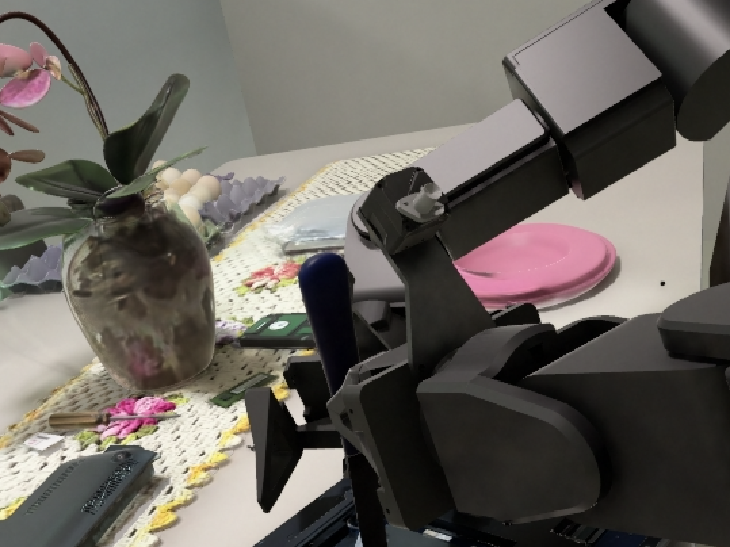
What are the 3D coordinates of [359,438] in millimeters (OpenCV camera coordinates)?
(-3, 80, 465)

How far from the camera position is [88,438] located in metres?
0.90

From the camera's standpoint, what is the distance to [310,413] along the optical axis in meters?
0.68

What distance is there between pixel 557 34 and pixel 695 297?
45.5cm

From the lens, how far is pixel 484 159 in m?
0.70

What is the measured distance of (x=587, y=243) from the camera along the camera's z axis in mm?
1084

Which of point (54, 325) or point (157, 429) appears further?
point (54, 325)

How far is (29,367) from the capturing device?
1139mm

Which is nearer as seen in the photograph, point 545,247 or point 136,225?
point 136,225

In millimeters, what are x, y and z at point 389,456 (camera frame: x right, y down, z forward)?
(10, 74, 388)

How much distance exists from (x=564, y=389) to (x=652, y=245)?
2.718 feet

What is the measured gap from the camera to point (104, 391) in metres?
1.01

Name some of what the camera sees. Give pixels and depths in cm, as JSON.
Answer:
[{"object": "vase", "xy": [142, 248], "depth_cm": 92.8}]

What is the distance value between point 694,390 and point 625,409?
0.03m

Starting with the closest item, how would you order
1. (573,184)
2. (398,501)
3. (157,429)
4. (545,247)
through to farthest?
(398,501)
(573,184)
(157,429)
(545,247)

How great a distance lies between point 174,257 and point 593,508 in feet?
2.21

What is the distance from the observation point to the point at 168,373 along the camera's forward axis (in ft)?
3.19

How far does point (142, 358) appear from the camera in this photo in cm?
95.7
